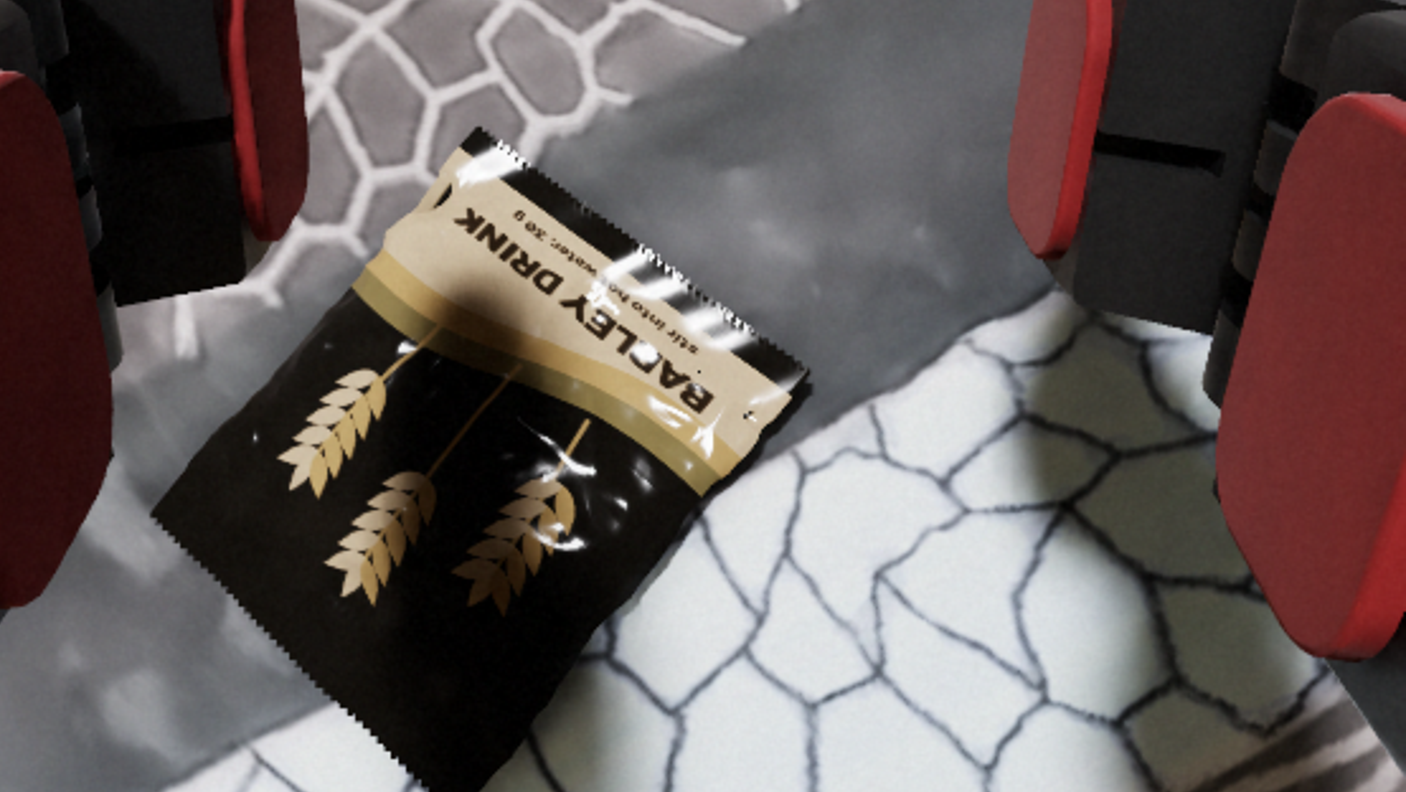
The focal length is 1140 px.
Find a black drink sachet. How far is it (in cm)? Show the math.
Location: (508, 460)
Endpoints: (302, 671), (636, 241)
Size in the image = sqrt((636 - 302)^2 + (671 - 241)^2) = 544 px
True size: about 12.1 cm
Depth = focal length * true size / size in the image = 1140 * 12.1 / 544 = 25.4 cm
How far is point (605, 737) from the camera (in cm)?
24.1
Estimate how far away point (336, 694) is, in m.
0.249
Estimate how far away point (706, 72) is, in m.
0.282
